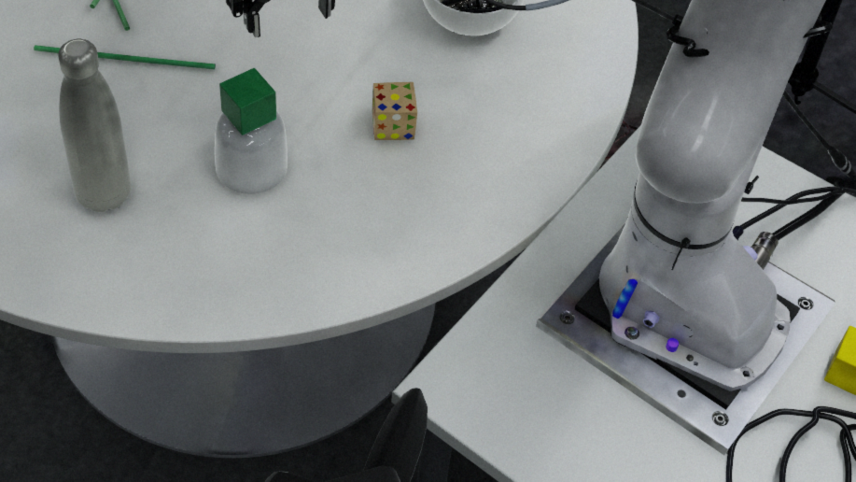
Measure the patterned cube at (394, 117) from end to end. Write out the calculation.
True size ≈ 7.5 cm
Edges: (394, 82), (394, 140)
Size in pixels = 140 - 82 = 58 px
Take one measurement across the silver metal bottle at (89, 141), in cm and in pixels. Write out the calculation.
True size ≈ 6.8 cm
Edges: (64, 146), (123, 136)
Size in pixels = √((123 - 64)² + (146 - 136)²) = 60 px
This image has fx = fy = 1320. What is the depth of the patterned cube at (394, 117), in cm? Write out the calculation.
Depth = focal length · true size / size in pixels = 1320 · 7.5 / 58 = 170.7 cm
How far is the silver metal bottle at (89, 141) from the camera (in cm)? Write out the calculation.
Depth = focal length · true size / size in pixels = 1320 · 6.8 / 60 = 149.6 cm
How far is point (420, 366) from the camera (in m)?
1.50
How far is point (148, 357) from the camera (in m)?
2.32
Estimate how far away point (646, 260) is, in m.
1.45
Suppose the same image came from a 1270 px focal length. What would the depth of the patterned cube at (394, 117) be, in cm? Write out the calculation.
Depth = focal length · true size / size in pixels = 1270 · 7.5 / 58 = 164.2 cm
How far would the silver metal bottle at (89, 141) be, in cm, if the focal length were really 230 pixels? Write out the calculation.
Depth = focal length · true size / size in pixels = 230 · 6.8 / 60 = 26.1 cm
